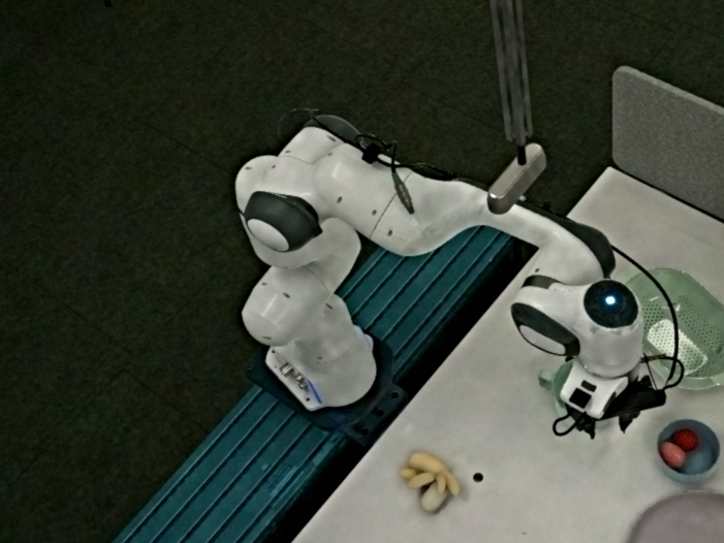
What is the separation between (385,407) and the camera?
223.6 centimetres

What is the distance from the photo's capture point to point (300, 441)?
2.246 m

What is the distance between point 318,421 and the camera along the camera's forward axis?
2154 mm

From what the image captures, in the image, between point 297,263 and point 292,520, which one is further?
point 292,520

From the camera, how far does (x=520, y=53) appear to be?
103.7 cm

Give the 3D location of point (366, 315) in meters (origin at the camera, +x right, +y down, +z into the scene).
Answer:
(0.009, 0.092, 2.377)

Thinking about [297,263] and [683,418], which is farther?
[683,418]

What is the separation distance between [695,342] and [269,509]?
89.2 cm

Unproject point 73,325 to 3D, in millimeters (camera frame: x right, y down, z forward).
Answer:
(-806, 151, 3227)

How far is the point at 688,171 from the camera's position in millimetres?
2303

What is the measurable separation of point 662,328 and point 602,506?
1.288ft

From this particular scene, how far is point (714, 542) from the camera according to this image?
1.978 m

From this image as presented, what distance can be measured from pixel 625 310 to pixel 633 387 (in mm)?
187

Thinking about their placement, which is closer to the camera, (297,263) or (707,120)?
(297,263)

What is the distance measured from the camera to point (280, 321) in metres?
1.847

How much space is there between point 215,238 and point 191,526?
1268 millimetres

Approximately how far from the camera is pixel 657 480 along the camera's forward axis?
2.063m
